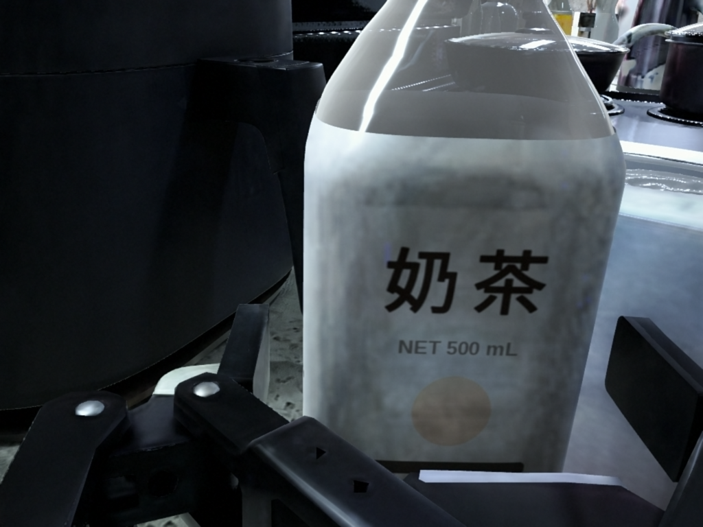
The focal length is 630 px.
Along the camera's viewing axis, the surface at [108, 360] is 0.281 meters out.
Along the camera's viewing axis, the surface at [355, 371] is 0.117 meters out.
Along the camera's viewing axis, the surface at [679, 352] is 0.139 meters out.
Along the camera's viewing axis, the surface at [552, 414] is 0.122 meters out.
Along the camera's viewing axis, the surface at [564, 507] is 0.091 meters out.
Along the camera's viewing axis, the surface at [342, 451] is 0.089 meters out.
